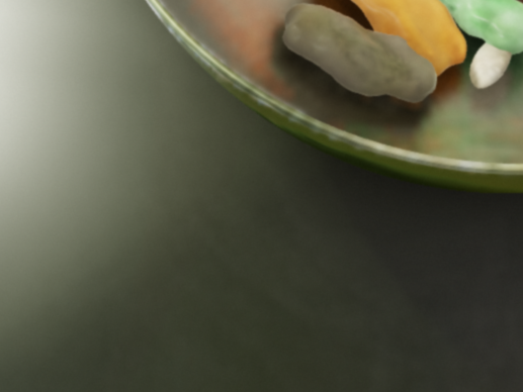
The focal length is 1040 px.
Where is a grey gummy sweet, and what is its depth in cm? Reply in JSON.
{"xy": [355, 44], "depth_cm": 17.3}
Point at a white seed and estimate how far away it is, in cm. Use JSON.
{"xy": [492, 59], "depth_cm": 18.4}
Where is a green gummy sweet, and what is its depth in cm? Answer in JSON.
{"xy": [474, 14], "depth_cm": 18.6}
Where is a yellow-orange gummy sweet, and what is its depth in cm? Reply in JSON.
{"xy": [431, 30], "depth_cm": 18.4}
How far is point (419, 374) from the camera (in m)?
0.178
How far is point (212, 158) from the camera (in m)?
0.189
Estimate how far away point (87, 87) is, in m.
0.194
